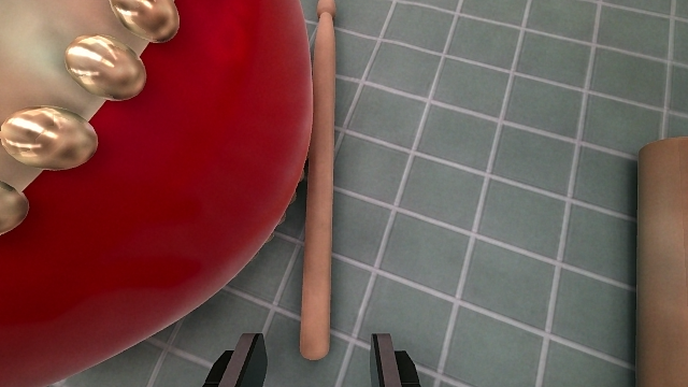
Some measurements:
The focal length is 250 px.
Compute the depth difference, the spot at (495, 89) minus the wooden drumstick at (324, 188).
25 millimeters
Work out how far the spot at (429, 245) is from the camera's viewpoint.
148 millimeters
The spot at (476, 140) is how far from the camera?
162 millimeters
If I'm looking through this camera, how far away is the spot at (344, 301)?
143 millimeters
Give the depth of the spot at (683, 229) relative to the camera.
120 millimeters
depth of the spot at (541, 186)
153 millimeters
